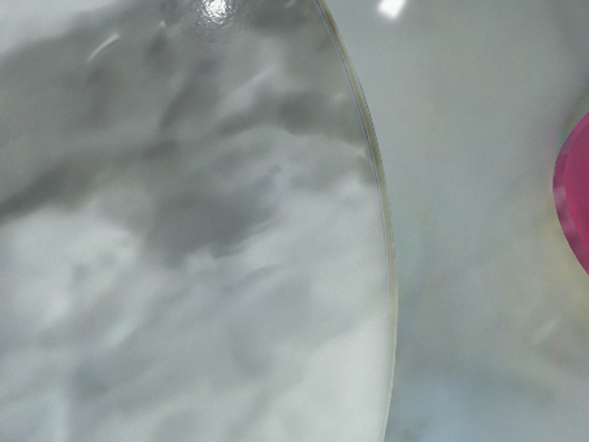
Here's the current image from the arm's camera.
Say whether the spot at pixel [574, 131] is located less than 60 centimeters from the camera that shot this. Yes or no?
no

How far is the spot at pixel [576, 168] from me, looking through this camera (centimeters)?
86.2

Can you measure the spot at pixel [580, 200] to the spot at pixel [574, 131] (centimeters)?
6.9

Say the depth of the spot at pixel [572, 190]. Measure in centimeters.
85.3

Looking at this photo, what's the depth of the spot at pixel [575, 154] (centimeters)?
86.8

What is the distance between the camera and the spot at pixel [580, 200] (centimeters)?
85.1

